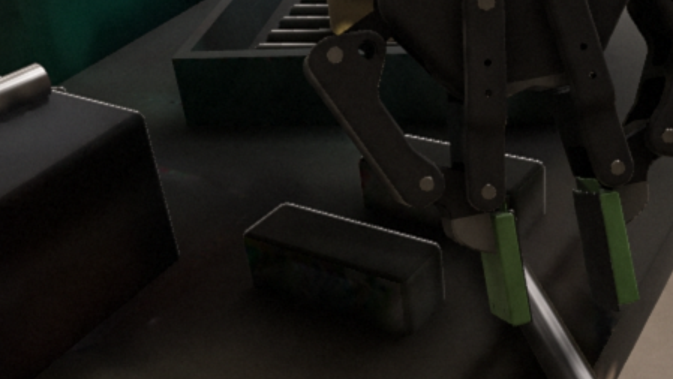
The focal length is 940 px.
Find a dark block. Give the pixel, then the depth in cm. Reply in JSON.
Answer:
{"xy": [281, 262], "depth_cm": 36.3}

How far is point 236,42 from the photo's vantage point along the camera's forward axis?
565 mm

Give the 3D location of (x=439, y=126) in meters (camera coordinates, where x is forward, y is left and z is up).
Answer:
(0.478, -0.052, 0.032)

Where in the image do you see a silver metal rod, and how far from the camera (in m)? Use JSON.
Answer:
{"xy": [547, 342], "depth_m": 0.313}

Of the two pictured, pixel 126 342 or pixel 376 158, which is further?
pixel 126 342

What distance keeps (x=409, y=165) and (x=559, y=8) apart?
0.065m

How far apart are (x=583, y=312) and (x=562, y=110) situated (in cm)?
8.3

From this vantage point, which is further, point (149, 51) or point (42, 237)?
point (149, 51)

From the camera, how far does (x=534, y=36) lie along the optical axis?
0.949 ft

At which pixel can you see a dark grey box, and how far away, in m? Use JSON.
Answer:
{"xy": [38, 274], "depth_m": 0.341}

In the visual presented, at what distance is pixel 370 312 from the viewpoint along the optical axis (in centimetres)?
34.7

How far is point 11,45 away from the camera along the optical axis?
571mm

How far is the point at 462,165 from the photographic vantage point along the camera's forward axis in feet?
1.015

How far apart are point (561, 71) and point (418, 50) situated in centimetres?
4.5

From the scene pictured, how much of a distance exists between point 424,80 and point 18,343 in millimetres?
230

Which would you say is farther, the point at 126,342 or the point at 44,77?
the point at 44,77

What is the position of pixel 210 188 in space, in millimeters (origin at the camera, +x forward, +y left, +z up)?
(453, 60, 1)

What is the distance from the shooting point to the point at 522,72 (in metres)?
0.290

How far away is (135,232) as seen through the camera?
37.9cm

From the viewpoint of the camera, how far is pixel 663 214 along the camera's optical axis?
0.389 m
